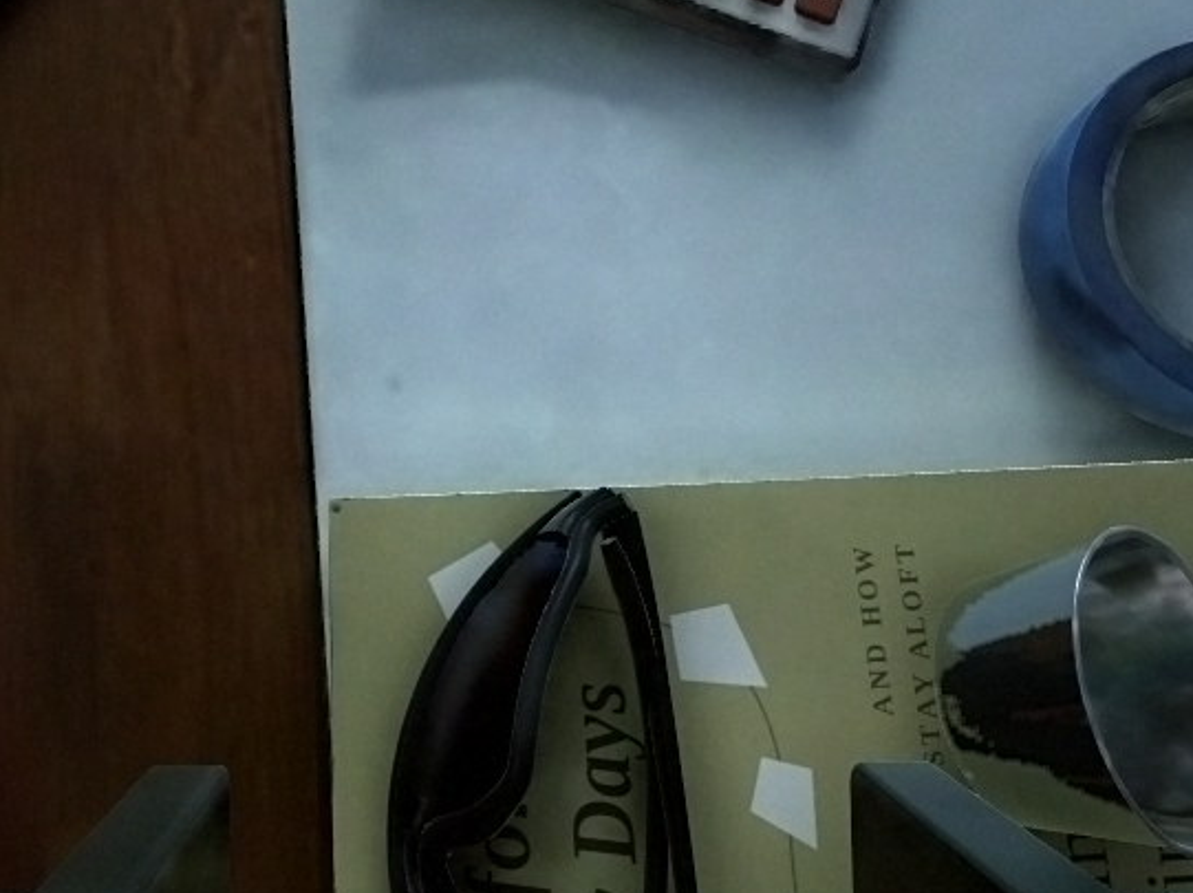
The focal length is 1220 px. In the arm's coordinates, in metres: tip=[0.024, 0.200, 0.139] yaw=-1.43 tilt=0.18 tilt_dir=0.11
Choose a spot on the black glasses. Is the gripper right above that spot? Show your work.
Black glasses: at (439, 750)
Spot straight below the gripper: (497, 766)
Error right in the image ≈ -0.011 m
Error up in the image ≈ 0.002 m
Image right, in the arm's axes = (cos(yaw), sin(yaw)) = (cos(-1.43), sin(-1.43)) = (0.140, -0.990)
Image up, in the arm's axes = (-sin(yaw), cos(yaw)) = (0.990, 0.140)
Move = error right · image right + error up · image up = -0.011 · (0.140, -0.990) + 0.002 · (0.990, 0.140) = (0.000, 0.011) m
Target = tip + move = (0.024, 0.200) + (0.000, 0.011) = (0.024, 0.211) m
Length of the move = √(0.000² + 0.011²) = 0.011 m
Lined up (within 0.02 m)? 0.011 < 0.02, so yes
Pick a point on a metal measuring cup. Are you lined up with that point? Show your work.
Metal measuring cup: at (1116, 678)
Spot straight below the gripper: (497, 766)
Error right in the image ≈ 0.124 m
Error up in the image ≈ 0.015 m
Image right, in the arm's axes = (cos(yaw), sin(yaw)) = (cos(-1.43), sin(-1.43)) = (0.140, -0.990)
Image up, in the arm's axes = (-sin(yaw), cos(yaw)) = (0.990, 0.140)
Move = error right · image right + error up · image up = 0.124 · (0.140, -0.990) + 0.015 · (0.990, 0.140) = (0.032, -0.121) m
Target = tip + move = (0.024, 0.200) + (0.032, -0.121) = (0.056, 0.079) m
Length of the move = √(0.032² + (-0.121)²) = 0.125 m
Lined up (within 0.02 m)? 0.125 ≥ 0.02, so no
